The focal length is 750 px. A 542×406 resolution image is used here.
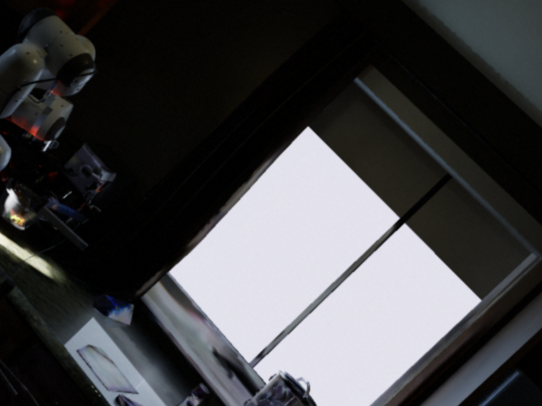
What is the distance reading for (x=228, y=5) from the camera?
281.6 cm

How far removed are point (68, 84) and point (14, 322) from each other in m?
0.749

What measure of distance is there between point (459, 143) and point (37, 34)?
1.453m

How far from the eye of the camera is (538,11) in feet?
5.861

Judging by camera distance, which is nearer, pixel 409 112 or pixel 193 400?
pixel 193 400

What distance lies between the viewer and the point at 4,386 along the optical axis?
7.033 ft

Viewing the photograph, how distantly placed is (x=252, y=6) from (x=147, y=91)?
51.2cm

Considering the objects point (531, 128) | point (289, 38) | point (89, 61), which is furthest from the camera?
point (289, 38)

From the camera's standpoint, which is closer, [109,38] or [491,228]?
[491,228]

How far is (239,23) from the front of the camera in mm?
2798

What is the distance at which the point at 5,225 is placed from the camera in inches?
96.18

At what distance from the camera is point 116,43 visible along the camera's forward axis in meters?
2.896

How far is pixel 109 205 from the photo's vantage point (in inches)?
107.90

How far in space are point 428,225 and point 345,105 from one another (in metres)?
0.545

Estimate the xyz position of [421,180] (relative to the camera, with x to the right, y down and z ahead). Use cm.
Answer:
(54.7, -8.3, 271.3)

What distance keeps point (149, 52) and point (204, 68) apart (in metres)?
0.234

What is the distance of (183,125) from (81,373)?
107.3cm

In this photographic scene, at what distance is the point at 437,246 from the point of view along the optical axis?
2.673 metres

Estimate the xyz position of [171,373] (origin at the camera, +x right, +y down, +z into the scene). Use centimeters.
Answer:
(-34.6, 59.6, 261.1)

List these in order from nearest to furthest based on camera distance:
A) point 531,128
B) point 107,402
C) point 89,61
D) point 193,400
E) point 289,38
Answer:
point 89,61
point 107,402
point 193,400
point 531,128
point 289,38

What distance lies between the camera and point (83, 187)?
2.594 meters

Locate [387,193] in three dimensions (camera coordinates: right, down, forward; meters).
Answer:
(0.426, -0.034, 2.733)

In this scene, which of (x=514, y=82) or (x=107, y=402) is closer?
(x=107, y=402)
